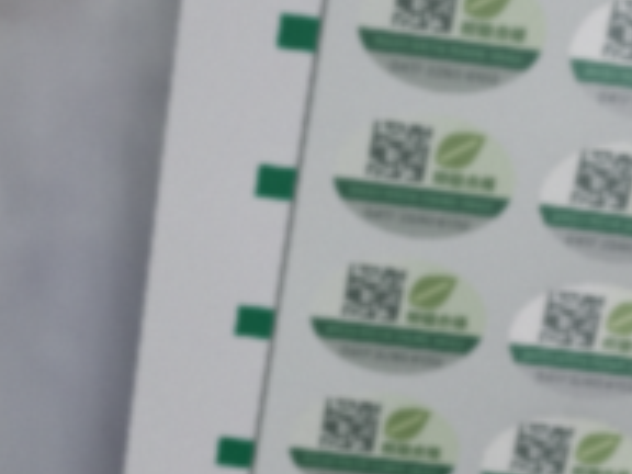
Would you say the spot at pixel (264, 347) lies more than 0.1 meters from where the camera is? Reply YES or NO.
YES
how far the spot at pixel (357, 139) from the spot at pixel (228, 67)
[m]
0.019 meters
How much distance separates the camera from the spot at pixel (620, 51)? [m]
0.254 meters
